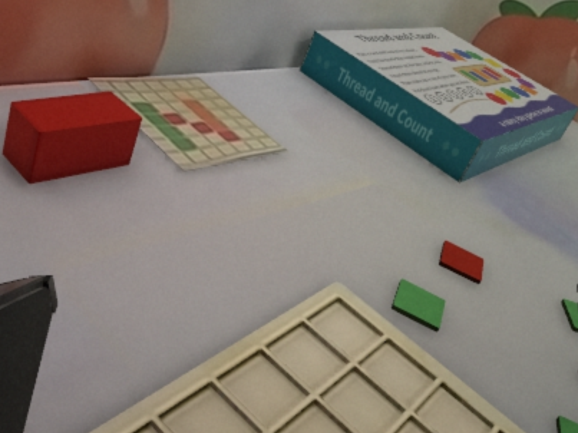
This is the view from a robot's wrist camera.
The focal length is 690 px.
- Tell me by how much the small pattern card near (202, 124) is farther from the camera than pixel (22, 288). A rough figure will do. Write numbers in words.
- Thirteen inches
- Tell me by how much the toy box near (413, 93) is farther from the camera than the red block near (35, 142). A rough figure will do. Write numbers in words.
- Seven inches
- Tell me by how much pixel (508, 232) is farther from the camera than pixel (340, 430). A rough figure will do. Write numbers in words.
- Seven inches
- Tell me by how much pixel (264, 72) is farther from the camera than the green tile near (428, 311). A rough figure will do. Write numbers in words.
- Seven inches
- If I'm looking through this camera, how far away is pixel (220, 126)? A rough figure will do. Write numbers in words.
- Seventeen inches
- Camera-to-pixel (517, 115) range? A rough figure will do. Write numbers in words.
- Twenty-one inches
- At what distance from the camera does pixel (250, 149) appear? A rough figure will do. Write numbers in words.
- Sixteen inches
